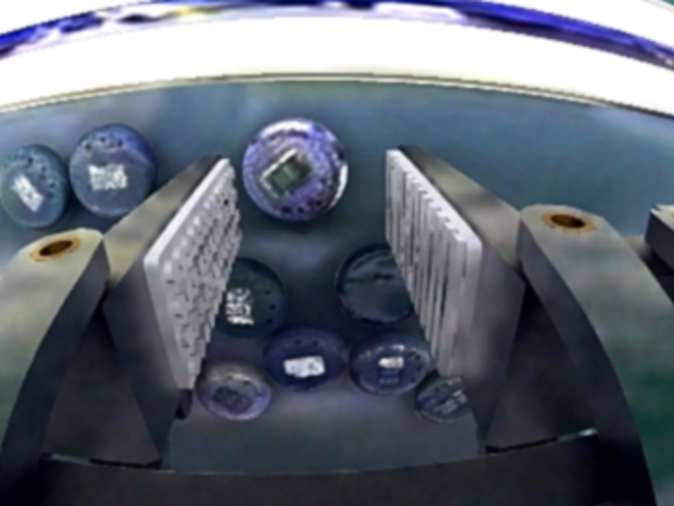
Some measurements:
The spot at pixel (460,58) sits 10.8 cm from the camera.
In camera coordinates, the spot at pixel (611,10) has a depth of 10.2 cm.
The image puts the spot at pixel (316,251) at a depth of 13.2 cm.
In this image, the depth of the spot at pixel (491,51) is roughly 10.8 cm.
